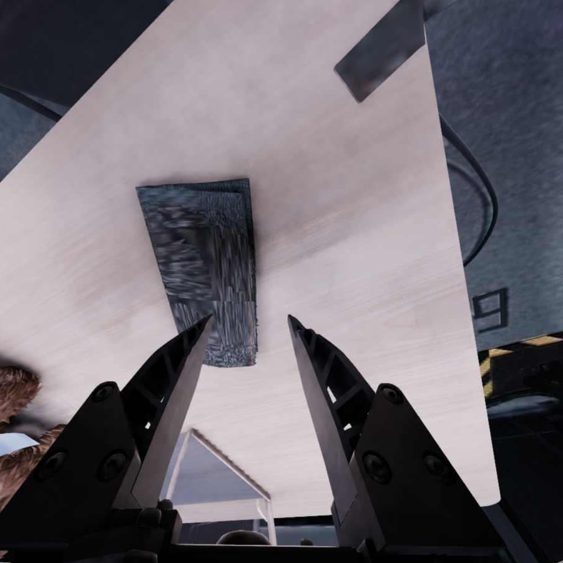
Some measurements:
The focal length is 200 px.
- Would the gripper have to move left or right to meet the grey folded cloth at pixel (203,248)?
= left
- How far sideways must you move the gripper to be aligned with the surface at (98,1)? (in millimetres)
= 88 to the left
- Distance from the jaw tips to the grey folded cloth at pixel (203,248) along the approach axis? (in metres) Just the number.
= 0.026
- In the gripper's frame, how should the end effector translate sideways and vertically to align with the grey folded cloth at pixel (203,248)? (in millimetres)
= 32 to the left; 37 up
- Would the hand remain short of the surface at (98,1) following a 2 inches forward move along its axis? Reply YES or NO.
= YES
